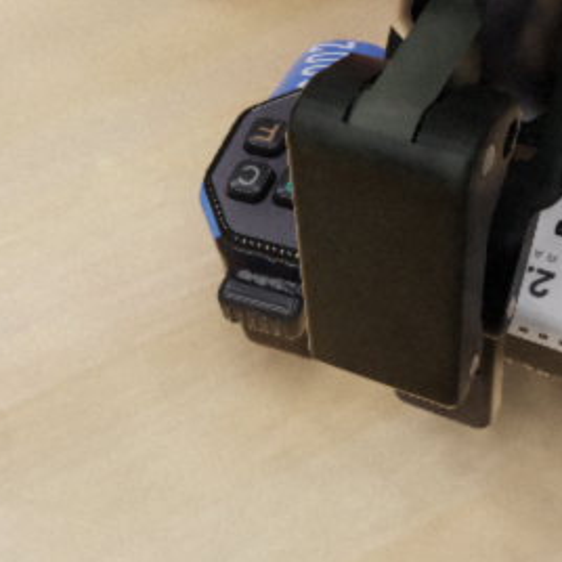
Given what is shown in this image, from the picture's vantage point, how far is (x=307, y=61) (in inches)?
12.23

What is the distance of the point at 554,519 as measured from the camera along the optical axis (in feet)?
0.849

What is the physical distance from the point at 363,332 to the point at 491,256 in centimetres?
2.9

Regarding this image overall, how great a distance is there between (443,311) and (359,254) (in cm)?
1.5

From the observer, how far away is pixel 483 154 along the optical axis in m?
0.165

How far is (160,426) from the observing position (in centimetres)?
28.2

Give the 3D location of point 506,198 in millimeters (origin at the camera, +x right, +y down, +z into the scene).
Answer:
(37, -14, 209)

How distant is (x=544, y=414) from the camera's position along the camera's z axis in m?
0.275

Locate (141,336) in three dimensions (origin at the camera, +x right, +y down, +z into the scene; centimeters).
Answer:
(-3.3, 1.3, 29.9)

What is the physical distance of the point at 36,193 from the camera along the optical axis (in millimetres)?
332

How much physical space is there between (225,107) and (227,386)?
0.305 feet

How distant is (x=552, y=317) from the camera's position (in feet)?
0.811

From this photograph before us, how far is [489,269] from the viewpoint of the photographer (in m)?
0.213

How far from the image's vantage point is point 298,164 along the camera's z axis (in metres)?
0.175

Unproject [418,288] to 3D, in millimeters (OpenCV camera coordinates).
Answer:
(20, 1, 183)
